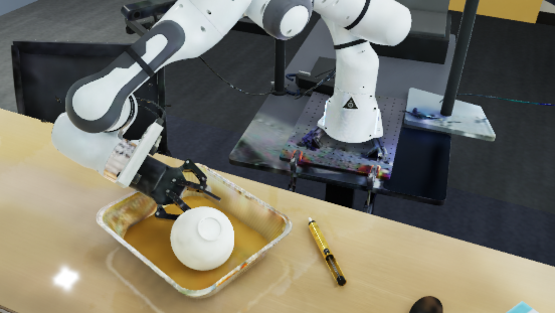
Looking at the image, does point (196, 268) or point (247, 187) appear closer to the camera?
point (196, 268)

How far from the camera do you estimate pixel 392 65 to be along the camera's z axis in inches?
79.61

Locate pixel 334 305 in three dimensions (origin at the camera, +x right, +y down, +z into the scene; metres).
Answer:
(0.104, 0.272, 0.977)

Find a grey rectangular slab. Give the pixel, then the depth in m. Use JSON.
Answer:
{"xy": [422, 107], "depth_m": 1.704}

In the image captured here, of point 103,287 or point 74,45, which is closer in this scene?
point 103,287

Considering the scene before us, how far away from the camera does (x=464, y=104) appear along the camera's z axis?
173.4cm

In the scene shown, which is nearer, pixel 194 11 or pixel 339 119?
pixel 194 11

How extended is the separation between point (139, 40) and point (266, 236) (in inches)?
17.89

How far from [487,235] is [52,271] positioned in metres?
1.88

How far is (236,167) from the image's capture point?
2.69 meters

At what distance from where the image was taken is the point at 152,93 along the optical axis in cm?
159.1

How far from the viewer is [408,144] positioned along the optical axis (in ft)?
5.14

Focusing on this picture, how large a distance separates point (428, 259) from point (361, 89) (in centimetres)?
51.1

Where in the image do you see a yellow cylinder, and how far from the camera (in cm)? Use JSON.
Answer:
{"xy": [317, 233], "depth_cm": 110.6}

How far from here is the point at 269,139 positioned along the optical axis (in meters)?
1.57

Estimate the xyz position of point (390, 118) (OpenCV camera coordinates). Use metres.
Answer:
(0.349, -0.117, 1.667)

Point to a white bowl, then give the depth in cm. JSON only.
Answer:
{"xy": [194, 242], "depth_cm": 98.7}

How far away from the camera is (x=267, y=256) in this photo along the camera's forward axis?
107.5cm

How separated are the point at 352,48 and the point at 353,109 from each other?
159mm

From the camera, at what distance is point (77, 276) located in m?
1.01
